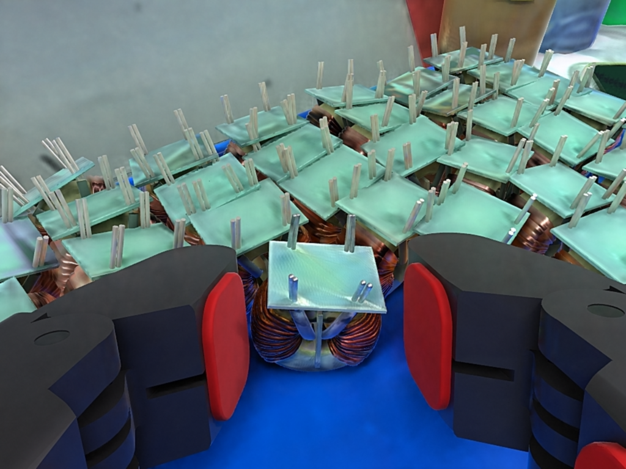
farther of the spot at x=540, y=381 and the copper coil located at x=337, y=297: the copper coil located at x=337, y=297
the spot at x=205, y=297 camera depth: 0.109 metres
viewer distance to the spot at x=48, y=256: 0.156 metres
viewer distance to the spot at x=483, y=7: 0.282 metres
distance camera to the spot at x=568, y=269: 0.111 metres
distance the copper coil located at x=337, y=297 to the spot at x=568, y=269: 0.060 metres
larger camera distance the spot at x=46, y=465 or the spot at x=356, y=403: the spot at x=356, y=403
